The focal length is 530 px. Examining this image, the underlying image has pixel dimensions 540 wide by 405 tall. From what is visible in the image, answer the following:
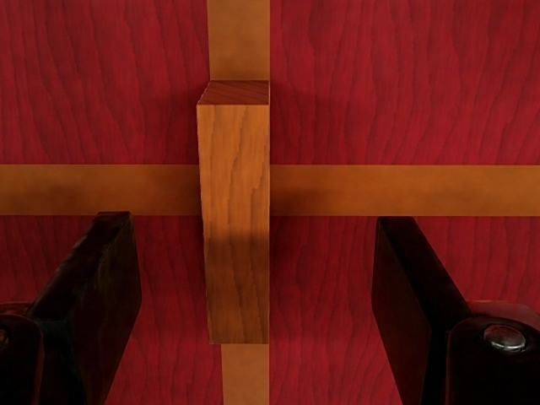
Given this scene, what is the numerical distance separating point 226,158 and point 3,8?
6.3 centimetres

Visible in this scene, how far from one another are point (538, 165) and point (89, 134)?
0.112 m

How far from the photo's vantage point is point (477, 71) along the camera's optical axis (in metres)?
0.124

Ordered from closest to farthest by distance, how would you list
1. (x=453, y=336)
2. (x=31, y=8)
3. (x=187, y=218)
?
1. (x=453, y=336)
2. (x=31, y=8)
3. (x=187, y=218)

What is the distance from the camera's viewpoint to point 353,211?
0.138 m

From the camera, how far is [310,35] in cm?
12.1

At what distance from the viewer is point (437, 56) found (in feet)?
0.404

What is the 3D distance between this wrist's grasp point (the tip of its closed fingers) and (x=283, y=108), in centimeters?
3.7

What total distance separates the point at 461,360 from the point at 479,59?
0.280ft

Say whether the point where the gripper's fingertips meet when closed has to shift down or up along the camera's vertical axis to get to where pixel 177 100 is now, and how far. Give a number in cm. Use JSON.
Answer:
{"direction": "up", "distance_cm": 3.5}

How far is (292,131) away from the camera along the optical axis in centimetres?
13.0

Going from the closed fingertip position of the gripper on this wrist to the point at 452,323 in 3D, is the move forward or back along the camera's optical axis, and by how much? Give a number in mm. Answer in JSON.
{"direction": "back", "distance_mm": 40}

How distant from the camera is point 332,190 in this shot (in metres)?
0.136

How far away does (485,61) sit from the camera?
0.405 ft

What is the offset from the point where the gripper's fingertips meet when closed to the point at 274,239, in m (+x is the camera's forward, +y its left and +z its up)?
(0.030, -0.004, 0.001)

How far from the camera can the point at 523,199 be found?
0.449ft

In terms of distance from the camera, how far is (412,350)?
0.080 m

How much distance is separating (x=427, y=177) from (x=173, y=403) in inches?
4.00

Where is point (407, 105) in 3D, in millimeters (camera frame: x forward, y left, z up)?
(127, -33, 23)

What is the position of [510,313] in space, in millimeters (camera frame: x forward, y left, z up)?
(76, -34, -16)

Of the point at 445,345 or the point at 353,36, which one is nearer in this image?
the point at 445,345

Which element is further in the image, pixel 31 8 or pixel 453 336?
pixel 31 8

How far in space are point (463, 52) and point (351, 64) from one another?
2.6cm

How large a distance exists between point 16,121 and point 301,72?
0.229 feet

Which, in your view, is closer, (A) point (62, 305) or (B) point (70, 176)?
(A) point (62, 305)

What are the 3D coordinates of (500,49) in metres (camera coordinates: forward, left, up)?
(0.122, -0.053, 0.035)

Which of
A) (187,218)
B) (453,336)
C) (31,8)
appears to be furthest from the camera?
(187,218)
